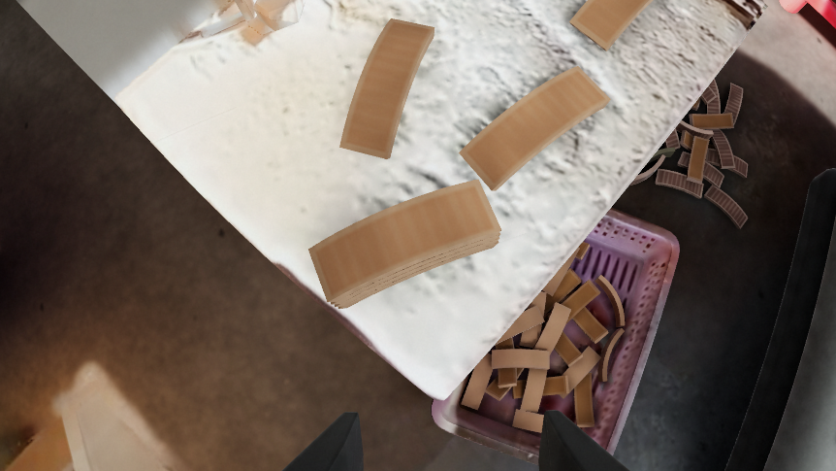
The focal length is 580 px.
The gripper must shift which way to line up with pixel (546, 150), left or right?
right
How far does the camera sit from pixel (546, 150)? In cm, please. Digits only.
23.9
To line the tool tip up with pixel (546, 150), do you move up or down in the image?
up
distance left right from fingers to pixel (468, 10)? In cm, please.
right 1.1
Check the wrist cam and decide if the hand goes up or down to aim at pixel (468, 10).
up
